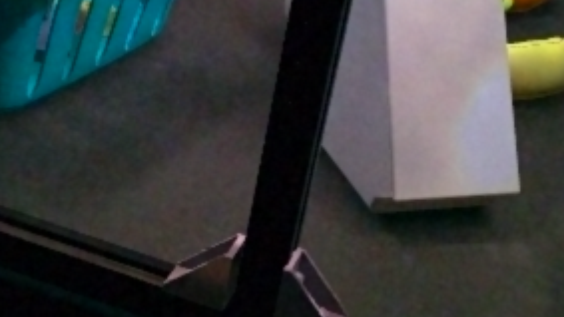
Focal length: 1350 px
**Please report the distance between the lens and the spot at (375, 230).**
69.7 cm.

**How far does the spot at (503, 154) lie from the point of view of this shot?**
70.7 cm.

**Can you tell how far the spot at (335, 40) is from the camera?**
51.5 cm.

